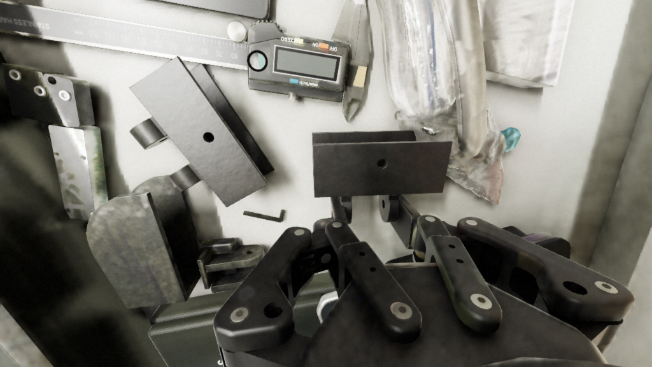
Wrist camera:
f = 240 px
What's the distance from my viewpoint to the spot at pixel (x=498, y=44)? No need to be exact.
13cm

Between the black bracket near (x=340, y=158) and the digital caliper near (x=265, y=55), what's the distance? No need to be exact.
8cm

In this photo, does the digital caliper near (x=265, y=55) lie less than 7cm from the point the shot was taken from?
nope

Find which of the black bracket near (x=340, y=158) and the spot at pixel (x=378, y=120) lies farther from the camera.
the spot at pixel (x=378, y=120)

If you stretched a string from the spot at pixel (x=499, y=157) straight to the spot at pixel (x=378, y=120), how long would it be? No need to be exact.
9cm

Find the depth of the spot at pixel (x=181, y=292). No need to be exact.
17cm

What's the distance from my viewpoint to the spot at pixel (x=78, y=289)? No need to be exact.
16cm

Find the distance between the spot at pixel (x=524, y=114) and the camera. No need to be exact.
18cm

